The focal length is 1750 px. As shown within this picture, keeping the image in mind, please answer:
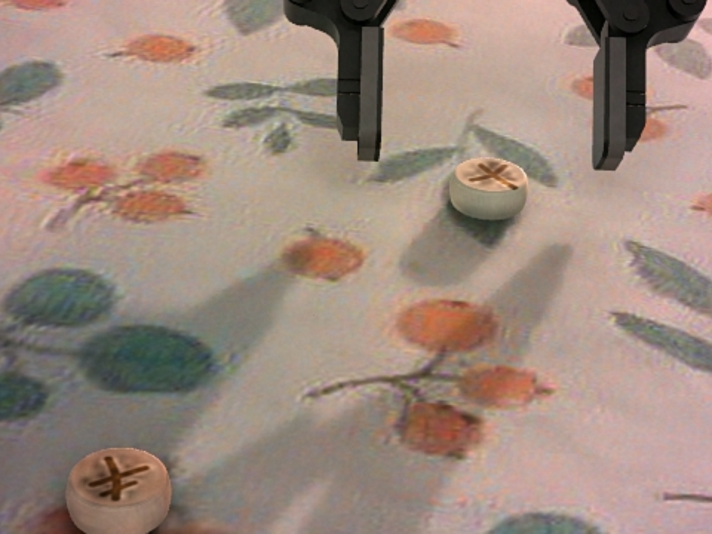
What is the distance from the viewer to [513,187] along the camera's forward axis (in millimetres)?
534

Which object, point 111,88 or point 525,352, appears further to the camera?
point 111,88

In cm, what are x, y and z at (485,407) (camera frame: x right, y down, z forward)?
(3.4, 3.7, 45.6)

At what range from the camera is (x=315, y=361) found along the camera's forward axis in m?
0.47

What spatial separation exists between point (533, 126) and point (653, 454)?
17.9 centimetres

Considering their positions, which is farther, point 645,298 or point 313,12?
point 313,12

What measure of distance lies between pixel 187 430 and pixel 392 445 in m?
0.05

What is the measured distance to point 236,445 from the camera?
43.9 centimetres

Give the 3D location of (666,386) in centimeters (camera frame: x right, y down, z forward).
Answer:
(8.3, 3.2, 46.6)

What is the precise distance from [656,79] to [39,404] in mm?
277

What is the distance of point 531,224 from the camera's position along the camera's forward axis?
1.759 ft

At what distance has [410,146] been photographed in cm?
57.7

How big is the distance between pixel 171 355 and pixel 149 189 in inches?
3.59

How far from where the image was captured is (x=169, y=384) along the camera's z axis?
1.510 feet

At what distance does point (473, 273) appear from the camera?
20.13 inches

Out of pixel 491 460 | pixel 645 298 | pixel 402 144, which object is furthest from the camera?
pixel 402 144

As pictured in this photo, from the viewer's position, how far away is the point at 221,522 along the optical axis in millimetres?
414

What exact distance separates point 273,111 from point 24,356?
16.0 centimetres

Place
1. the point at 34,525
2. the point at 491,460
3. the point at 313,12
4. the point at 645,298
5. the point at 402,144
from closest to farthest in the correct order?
the point at 34,525 → the point at 491,460 → the point at 645,298 → the point at 313,12 → the point at 402,144

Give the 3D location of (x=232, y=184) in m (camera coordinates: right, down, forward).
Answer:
(-0.039, -0.026, 0.552)

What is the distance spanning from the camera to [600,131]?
53.8 cm

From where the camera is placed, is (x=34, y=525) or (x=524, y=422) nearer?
(x=34, y=525)

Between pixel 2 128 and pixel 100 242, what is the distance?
0.266ft
